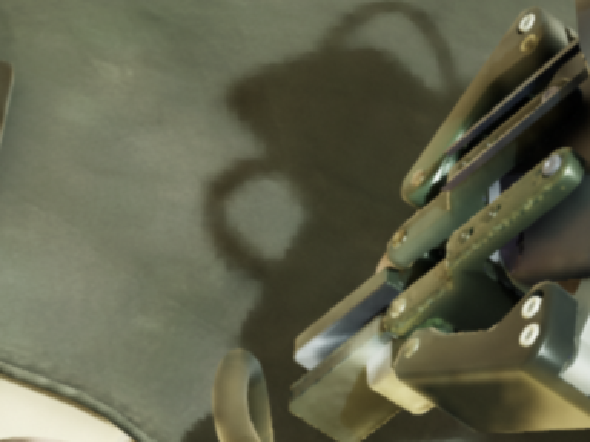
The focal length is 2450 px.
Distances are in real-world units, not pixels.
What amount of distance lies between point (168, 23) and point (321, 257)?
0.136 m

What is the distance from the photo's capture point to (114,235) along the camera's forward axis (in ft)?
2.639

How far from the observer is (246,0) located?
921 mm

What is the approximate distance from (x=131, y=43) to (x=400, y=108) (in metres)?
0.101

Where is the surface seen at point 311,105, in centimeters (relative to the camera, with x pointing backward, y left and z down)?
(-87.3, -0.6, -4.1)

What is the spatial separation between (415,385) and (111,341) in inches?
8.49

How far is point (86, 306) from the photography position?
775 mm

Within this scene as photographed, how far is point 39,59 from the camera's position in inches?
34.79

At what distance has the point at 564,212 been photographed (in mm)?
550

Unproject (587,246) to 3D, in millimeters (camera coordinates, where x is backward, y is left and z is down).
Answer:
(-535, -64, 6)

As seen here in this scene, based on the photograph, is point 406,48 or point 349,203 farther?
point 406,48

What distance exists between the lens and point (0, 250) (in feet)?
2.607

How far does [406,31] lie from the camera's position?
3.005ft

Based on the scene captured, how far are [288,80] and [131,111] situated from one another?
2.36 inches

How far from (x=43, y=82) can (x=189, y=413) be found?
171 millimetres

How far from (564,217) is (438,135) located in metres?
0.077

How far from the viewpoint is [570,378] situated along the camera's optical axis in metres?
0.527

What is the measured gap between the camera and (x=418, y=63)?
0.903 metres

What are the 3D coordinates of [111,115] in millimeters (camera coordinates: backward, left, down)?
(-857, 64, -37)
